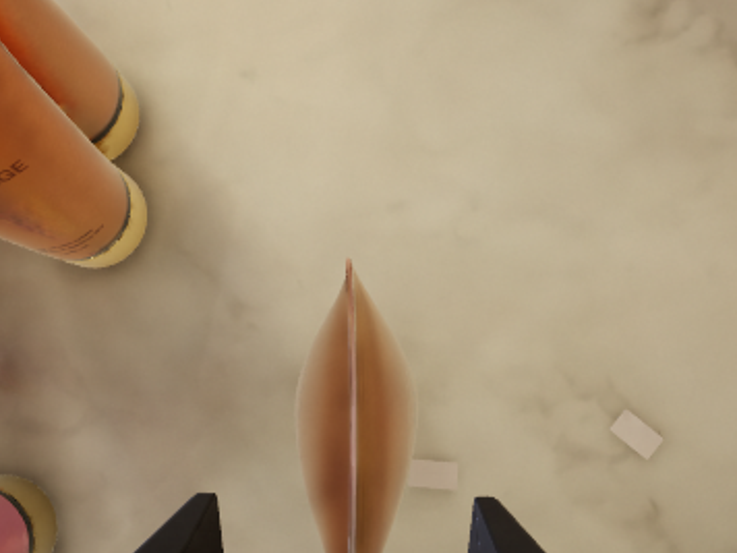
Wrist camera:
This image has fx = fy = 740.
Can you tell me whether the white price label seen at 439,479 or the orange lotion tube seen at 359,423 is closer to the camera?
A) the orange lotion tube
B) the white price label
A)

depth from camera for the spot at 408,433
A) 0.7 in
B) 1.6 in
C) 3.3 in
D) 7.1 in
D)

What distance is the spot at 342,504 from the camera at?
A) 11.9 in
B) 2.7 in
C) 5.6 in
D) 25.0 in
C)

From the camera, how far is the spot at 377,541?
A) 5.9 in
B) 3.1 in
A)

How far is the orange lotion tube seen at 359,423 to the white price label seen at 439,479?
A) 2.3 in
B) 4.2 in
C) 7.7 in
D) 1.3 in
C)

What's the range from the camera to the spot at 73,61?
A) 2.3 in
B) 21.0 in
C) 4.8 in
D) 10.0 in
D)

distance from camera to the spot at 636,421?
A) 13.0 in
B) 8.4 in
A)

